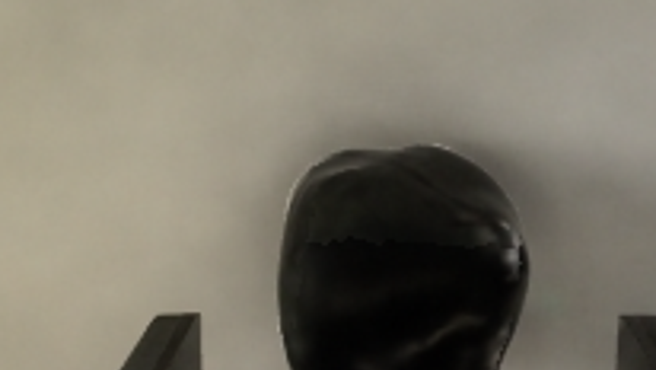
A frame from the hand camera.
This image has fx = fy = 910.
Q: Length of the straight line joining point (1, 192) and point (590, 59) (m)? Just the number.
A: 0.145
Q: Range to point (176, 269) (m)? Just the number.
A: 0.228
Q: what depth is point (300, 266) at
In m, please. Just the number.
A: 0.177
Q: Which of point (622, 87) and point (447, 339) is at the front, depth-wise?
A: point (447, 339)
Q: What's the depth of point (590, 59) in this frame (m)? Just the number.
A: 0.207
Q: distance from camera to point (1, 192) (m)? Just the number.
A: 0.226
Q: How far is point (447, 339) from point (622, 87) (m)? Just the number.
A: 0.075
